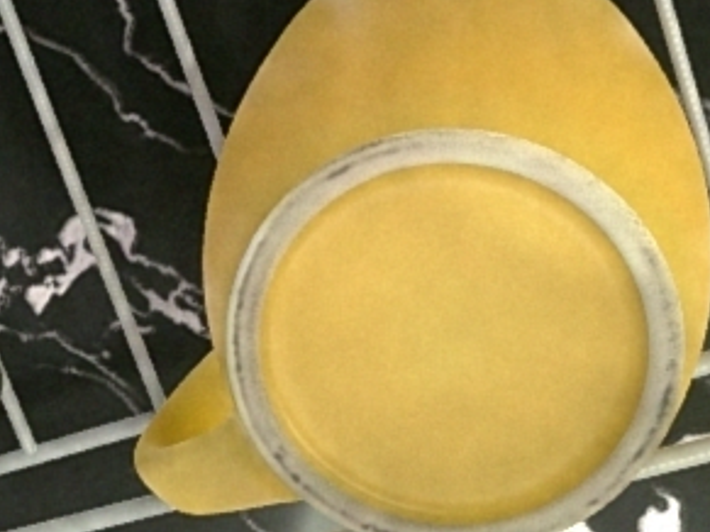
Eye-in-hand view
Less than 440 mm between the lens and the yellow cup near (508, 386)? Yes
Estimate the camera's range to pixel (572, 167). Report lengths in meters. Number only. 0.167
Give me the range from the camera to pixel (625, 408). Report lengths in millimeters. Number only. 177
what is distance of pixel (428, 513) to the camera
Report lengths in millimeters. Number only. 183
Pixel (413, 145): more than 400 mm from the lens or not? No
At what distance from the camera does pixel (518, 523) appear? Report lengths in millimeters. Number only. 182
